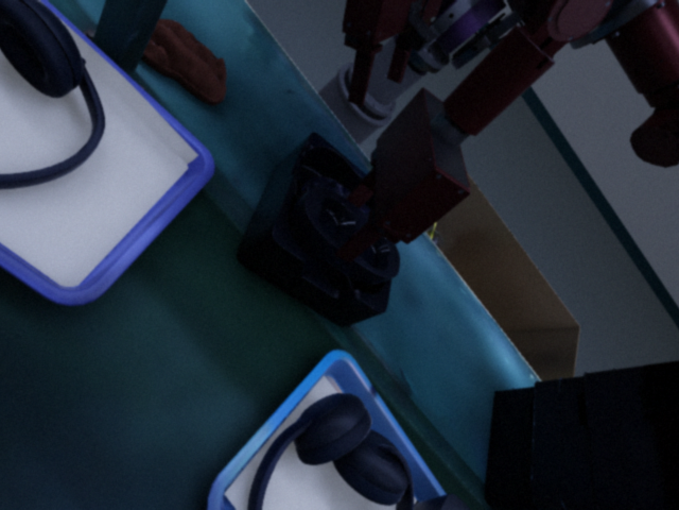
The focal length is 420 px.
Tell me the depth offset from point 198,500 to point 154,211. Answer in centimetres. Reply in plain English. About 6.2 cm.
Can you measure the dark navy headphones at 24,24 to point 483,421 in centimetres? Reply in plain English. Looks like 83.8 cm.
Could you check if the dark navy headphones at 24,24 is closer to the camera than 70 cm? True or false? True.
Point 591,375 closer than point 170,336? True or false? False.
